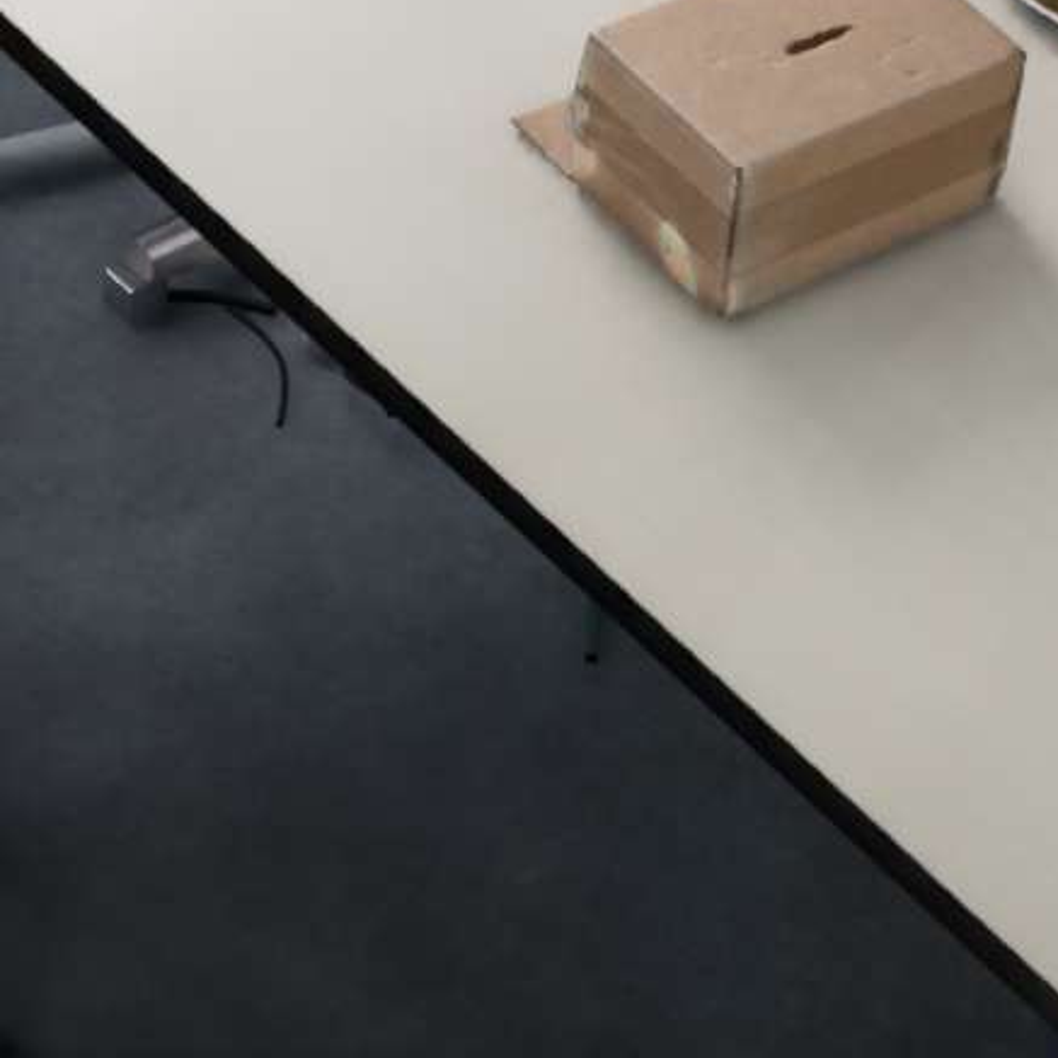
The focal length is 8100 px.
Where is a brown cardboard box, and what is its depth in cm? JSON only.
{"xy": [729, 98], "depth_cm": 425.1}
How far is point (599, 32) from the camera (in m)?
4.276
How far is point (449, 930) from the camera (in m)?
4.960
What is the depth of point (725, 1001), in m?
4.948
